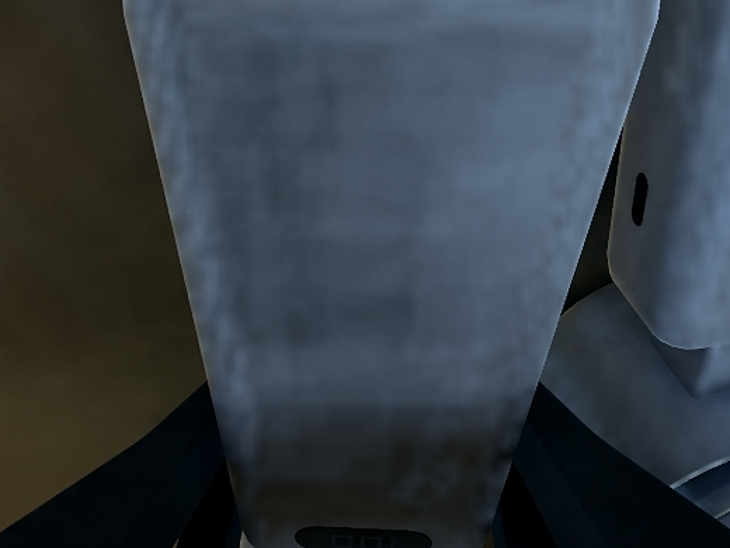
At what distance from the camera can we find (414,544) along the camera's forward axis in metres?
0.096

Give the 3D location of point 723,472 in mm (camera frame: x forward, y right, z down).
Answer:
(114, 63, 35)

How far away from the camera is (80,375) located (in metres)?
0.139

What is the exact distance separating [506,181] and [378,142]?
0.011 meters

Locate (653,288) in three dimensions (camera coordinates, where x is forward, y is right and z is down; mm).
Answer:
(97, 44, 2)

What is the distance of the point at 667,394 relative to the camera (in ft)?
0.378

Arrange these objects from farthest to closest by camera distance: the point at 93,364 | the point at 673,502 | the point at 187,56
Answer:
the point at 93,364 → the point at 673,502 → the point at 187,56

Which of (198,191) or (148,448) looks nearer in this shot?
(198,191)

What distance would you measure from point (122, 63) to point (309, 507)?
0.070 meters

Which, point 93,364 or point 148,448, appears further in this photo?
point 93,364

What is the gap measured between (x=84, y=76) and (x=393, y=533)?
82 mm

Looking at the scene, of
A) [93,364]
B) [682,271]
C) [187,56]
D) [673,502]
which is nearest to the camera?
[187,56]

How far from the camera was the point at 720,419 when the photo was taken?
0.108 meters

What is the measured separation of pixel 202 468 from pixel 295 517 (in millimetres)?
17

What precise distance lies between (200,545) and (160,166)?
0.068 metres

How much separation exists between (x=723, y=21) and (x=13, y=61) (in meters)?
0.092

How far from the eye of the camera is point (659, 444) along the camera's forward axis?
111 mm

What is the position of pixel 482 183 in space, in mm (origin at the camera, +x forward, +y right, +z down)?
(52, 10, -7)

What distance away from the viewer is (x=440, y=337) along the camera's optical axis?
65 mm

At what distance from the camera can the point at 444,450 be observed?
0.079 m

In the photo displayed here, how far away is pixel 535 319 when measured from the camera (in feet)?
0.207

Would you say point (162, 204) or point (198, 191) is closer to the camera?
point (198, 191)

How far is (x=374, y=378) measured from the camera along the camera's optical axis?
2.74 inches
